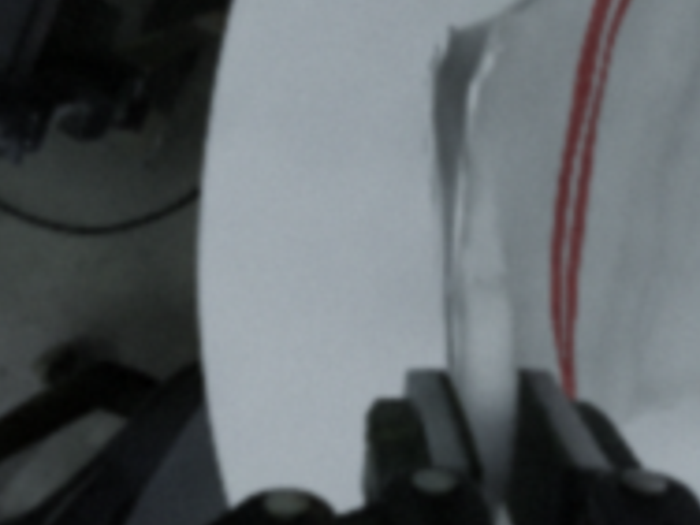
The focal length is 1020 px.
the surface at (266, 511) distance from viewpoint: 4.5 inches.
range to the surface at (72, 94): 14.9 inches.
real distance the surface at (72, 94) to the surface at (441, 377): 10.2 inches.
